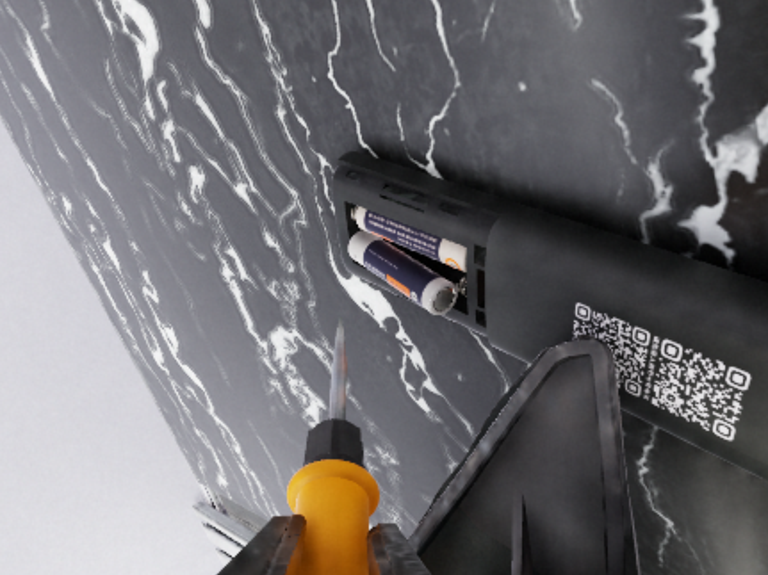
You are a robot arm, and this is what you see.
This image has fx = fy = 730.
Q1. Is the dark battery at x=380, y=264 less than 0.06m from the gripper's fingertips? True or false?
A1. False.

